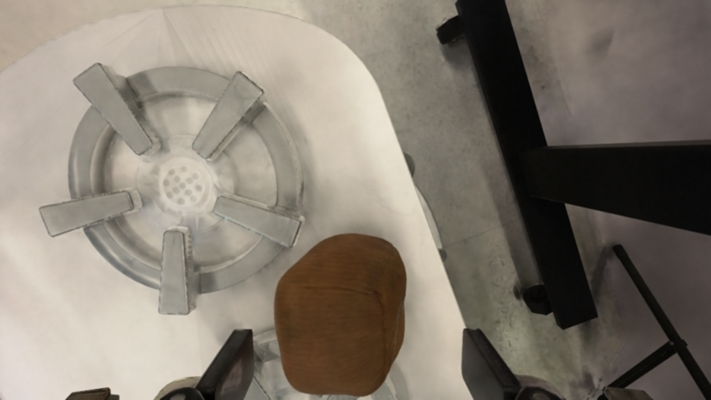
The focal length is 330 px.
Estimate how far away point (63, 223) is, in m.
0.175
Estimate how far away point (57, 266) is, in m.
0.205
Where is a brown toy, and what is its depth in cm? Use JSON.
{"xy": [341, 332], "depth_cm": 13.9}
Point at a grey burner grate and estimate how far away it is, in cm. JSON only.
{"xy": [151, 194], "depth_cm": 18.9}
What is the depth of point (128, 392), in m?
0.218
